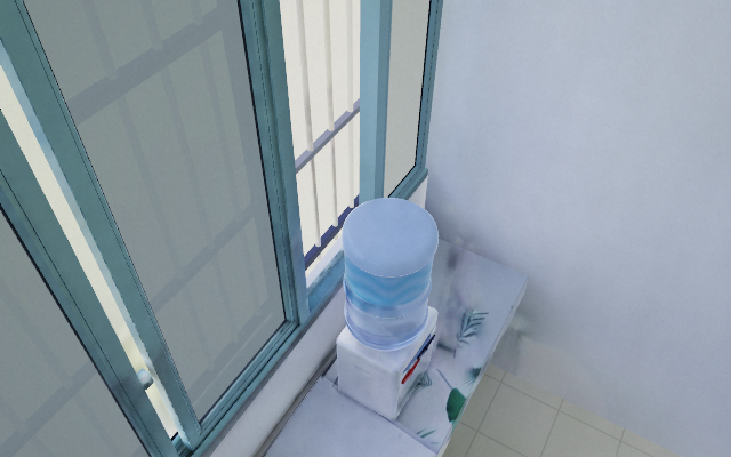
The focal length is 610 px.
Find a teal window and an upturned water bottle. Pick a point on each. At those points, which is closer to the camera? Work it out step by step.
Teal window: at (321, 290), depth ≈ 204.0 cm
Upturned water bottle: at (375, 246), depth ≈ 157.7 cm
Compare the depths: 157.7 < 204.0
Closer to the camera: upturned water bottle
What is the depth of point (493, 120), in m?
2.153
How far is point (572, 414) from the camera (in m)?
2.943
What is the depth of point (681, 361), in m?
2.428
